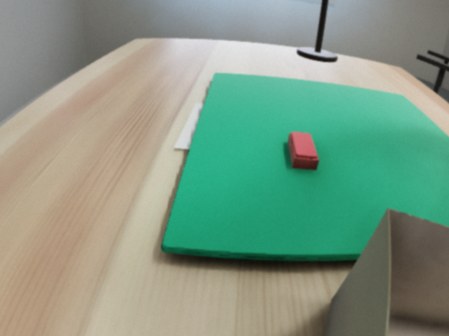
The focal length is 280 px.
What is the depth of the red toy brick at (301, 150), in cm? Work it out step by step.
Actual span ≈ 1.7 cm
Opposite edges: (289, 153), (315, 148)
Span in the image = sqrt((315 - 289)^2 + (153 - 148)^2) = 26 px
Depth = focal length * actual span / span in the image = 280 * 1.7 / 26 = 18.3 cm
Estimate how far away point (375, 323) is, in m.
0.051
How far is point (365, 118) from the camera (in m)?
0.244
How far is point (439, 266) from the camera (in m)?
0.076
